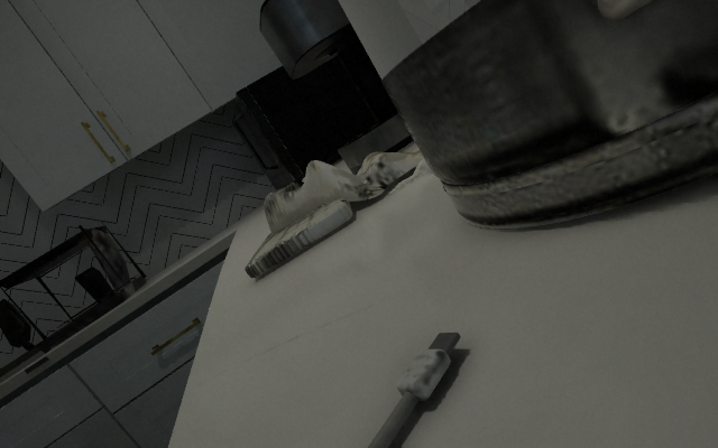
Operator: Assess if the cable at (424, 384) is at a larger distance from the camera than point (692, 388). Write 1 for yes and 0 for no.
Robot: 1
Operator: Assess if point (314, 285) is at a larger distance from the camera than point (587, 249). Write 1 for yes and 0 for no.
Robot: 1
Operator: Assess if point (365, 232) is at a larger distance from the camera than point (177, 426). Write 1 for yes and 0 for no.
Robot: 1
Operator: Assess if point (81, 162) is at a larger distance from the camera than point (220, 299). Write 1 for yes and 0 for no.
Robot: 1
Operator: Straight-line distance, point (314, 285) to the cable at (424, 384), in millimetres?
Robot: 147 millimetres
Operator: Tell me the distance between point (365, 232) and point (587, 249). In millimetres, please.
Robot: 173 millimetres
